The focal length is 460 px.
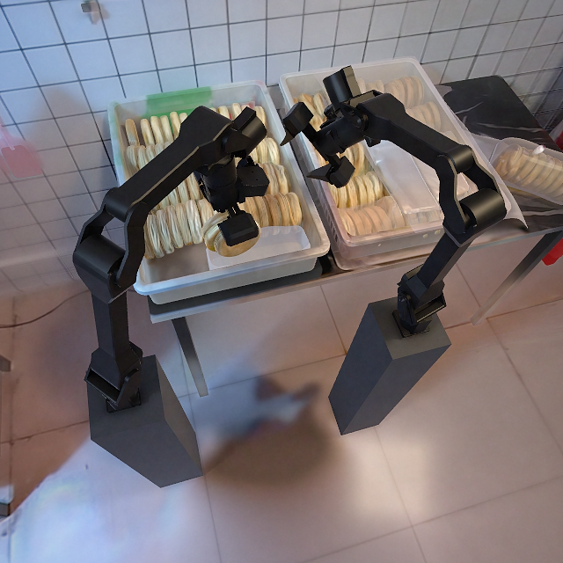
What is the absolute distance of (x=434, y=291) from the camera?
90.2 centimetres

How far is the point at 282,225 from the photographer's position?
1077 mm

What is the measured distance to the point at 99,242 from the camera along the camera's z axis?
630 mm

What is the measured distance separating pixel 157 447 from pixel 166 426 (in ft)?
0.505

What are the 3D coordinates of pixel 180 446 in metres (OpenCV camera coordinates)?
(-0.241, 0.394, 1.107)

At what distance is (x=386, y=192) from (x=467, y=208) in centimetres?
45.7

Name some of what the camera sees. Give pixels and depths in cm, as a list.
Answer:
- cookie (166, 237): 102.3 cm
- plastic tray (347, 247): 105.3 cm

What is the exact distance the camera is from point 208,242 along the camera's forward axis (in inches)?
36.62

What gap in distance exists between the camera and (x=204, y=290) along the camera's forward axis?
101.6 centimetres

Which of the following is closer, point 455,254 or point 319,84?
point 455,254

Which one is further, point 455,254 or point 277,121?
point 277,121

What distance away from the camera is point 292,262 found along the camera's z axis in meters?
1.015

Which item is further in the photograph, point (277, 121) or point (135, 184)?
point (277, 121)

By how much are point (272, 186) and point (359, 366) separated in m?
0.519

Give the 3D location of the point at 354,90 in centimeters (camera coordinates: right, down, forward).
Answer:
(13.0, -34.4, 83.2)

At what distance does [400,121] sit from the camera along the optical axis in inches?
29.73

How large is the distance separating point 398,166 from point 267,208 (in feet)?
1.090

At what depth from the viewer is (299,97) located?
1.299m
